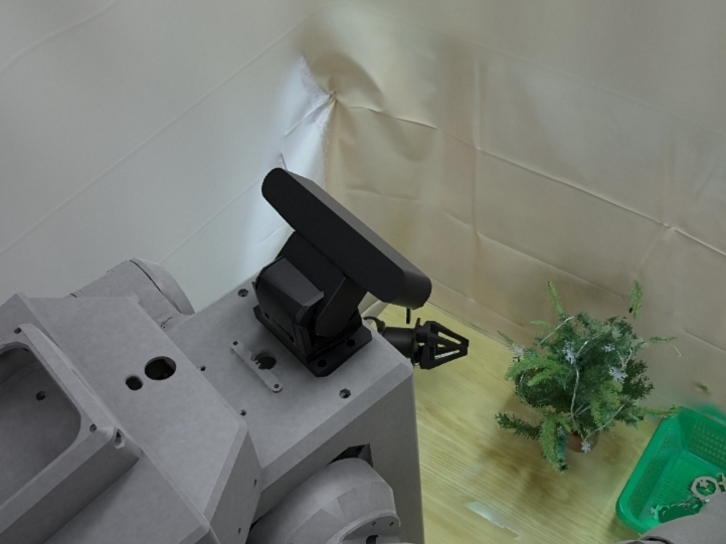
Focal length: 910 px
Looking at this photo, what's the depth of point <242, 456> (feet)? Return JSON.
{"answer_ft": 2.2}

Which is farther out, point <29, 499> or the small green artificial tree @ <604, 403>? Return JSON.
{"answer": "small green artificial tree @ <604, 403>"}

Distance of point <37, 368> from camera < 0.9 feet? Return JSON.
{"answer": false}

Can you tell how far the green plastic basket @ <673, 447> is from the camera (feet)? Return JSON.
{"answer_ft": 5.4}

